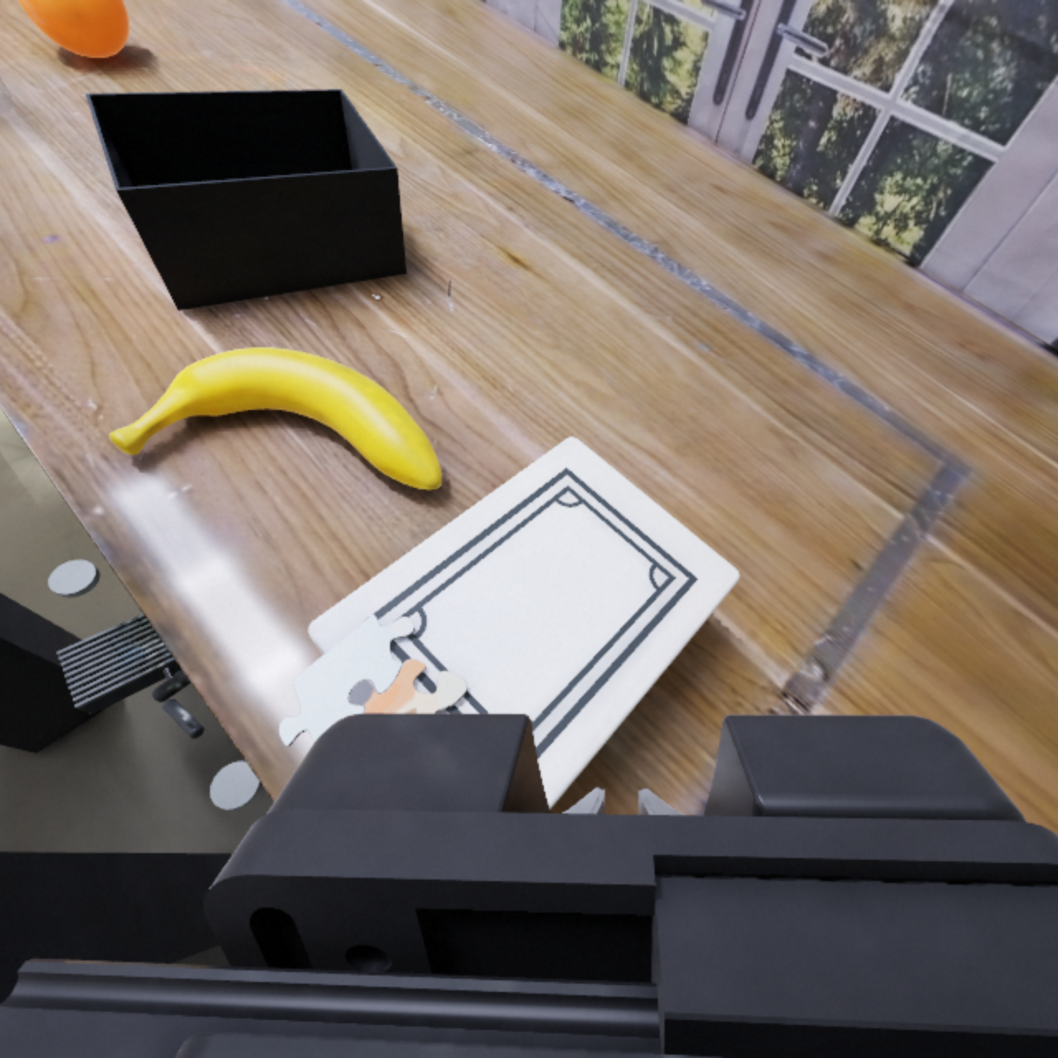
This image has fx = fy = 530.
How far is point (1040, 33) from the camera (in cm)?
44.3
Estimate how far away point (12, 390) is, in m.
0.305
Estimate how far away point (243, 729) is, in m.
0.238
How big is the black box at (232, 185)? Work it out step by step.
Actual size ≈ 16.3 cm
Edge pixels: (124, 203), (393, 160)
Size in the image = sqrt((393 - 124)^2 + (203 - 160)^2) = 272 px
